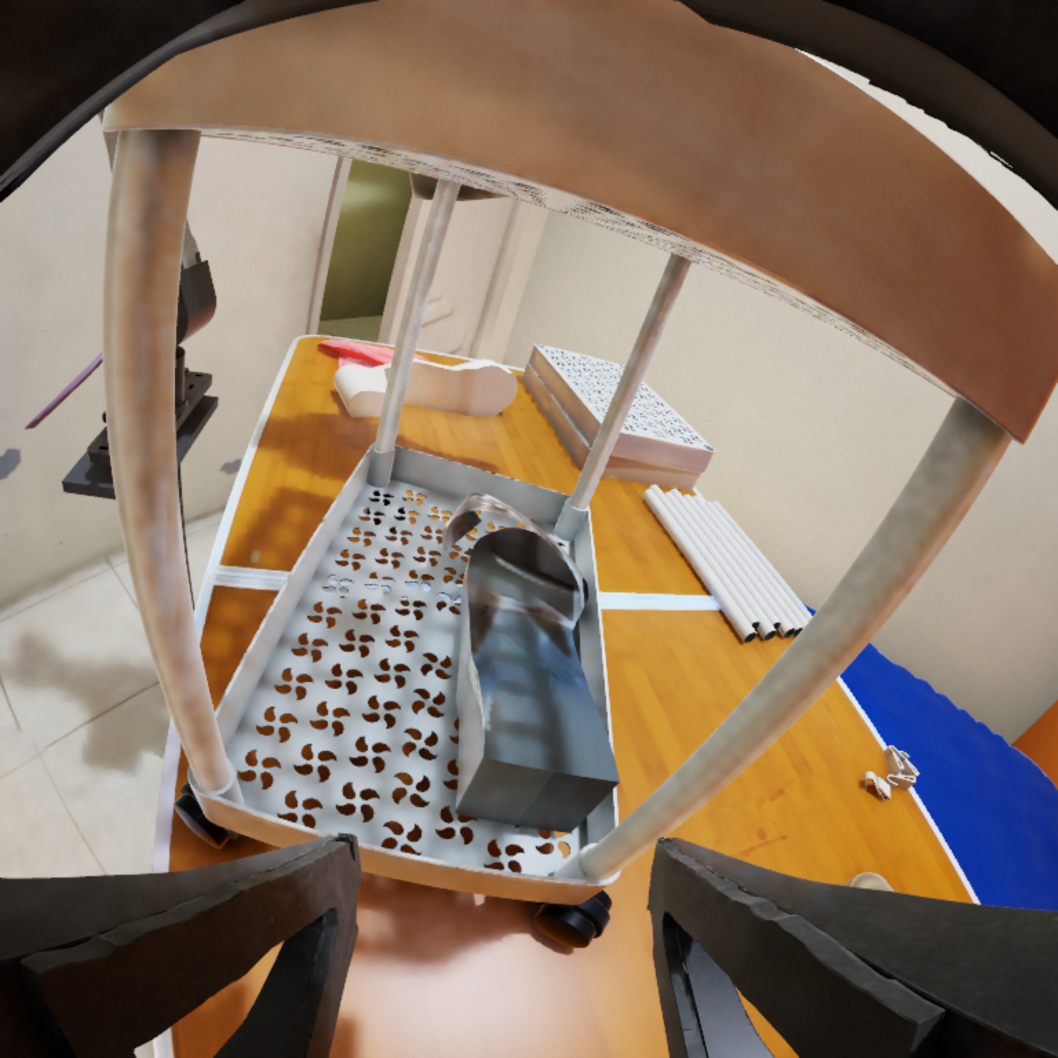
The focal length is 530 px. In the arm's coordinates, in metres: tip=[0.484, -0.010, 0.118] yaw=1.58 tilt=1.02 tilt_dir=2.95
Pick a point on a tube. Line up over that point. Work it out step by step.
Tube: pixel (931, 511)
Where the gripper would land: (391, 980)
Error right in the picture ~ 0.072 m
Error up in the picture ~ 0.046 m
Picture right, in the arm's axes = (cos(yaw), sin(yaw)) = (cos(1.58), sin(1.58)) = (-0.009, 1.000)
Picture up, in the arm's axes = (-sin(yaw), cos(yaw)) = (-1.000, -0.009)
Move = error right * picture right + error up * picture up = 0.072 * (-0.009, 1.000) + 0.046 * (-1.000, -0.009) = (-0.047, 0.072) m
Goal = tip + move = (0.484, -0.010) + (-0.047, 0.072) = (0.437, 0.062) m
Distance to move = sqrt((-0.047)**2 + 0.072**2) = 0.086 m
Lined up before moving (within 0.02 m)? 0.086 >= 0.02, so no
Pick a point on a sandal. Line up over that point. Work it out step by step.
Sandal: pixel (522, 740)
Where the gripper would land: (391, 980)
Error right in the picture ~ 0.034 m
Error up in the picture ~ 0.098 m
Picture right, in the arm's axes = (cos(yaw), sin(yaw)) = (cos(1.58), sin(1.58)) = (-0.009, 1.000)
Picture up, in the arm's axes = (-sin(yaw), cos(yaw)) = (-1.000, -0.009)
Move = error right * picture right + error up * picture up = 0.034 * (-0.009, 1.000) + 0.098 * (-1.000, -0.009) = (-0.098, 0.033) m
Goal = tip + move = (0.484, -0.010) + (-0.098, 0.033) = (0.386, 0.023) m
Distance to move = sqrt((-0.098)**2 + 0.033**2) = 0.103 m
Lined up before moving (within 0.02 m)? 0.103 >= 0.02, so no
